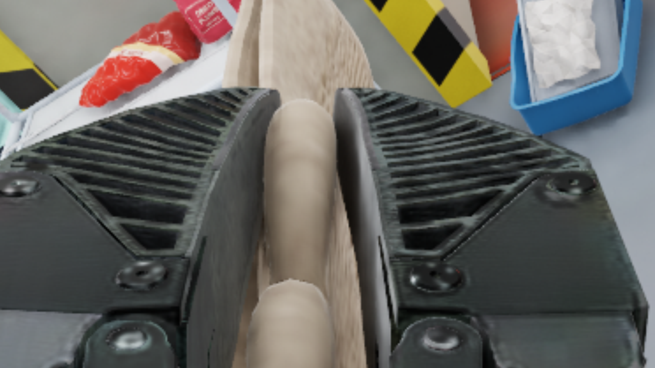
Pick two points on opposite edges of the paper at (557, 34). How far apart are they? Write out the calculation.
Physical span: about 10.7 cm
Endpoints: (530, 39), (594, 28)
Span in the image = sqrt((594 - 530)^2 + (39 - 28)^2) = 65 px
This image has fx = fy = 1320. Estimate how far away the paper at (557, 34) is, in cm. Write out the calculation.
Distance from the camera = focal length * physical span / span in the image = 1320 * 10.7 / 65 = 217.3 cm
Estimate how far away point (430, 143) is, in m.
0.167
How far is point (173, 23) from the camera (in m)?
2.071
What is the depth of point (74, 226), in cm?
14.0
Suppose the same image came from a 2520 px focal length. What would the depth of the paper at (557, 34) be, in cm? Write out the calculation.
Distance from the camera = focal length * physical span / span in the image = 2520 * 10.7 / 65 = 414.8 cm
